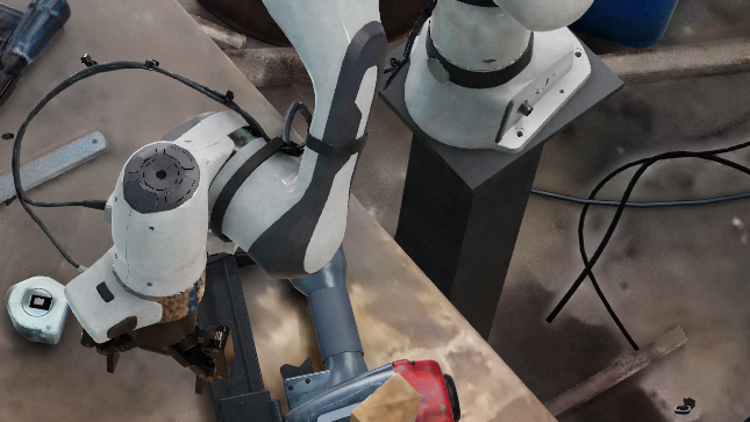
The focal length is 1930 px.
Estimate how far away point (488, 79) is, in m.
2.11
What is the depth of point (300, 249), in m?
1.71
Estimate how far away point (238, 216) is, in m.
1.73
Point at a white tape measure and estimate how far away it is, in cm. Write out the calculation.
Pixel: (28, 312)
Edges: (37, 276), (37, 341)
Size in the image = 341 − 276 = 65 px
Actual size ≈ 7.1 cm
Depth = focal length × actual size ÷ size in the image = 1930 × 7.1 ÷ 65 = 210.8 cm
